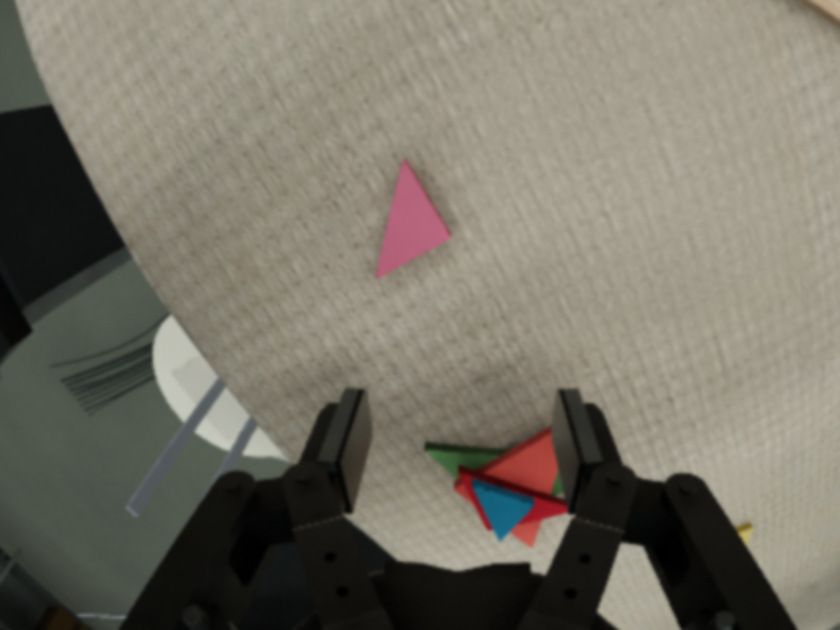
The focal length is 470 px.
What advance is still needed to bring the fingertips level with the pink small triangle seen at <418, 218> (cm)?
Approx. 5.2 centimeters
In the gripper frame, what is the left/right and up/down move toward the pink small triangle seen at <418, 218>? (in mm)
Left: 17 millimeters / up: 52 millimeters
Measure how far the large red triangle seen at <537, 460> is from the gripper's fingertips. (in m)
Approx. 0.088 meters
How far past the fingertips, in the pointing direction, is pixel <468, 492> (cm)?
Approx. 3.9 centimeters
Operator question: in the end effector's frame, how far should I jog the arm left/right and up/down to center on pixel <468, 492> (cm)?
Right: 0.3 centimeters / down: 8.3 centimeters
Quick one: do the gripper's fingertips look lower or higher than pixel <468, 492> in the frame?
Higher
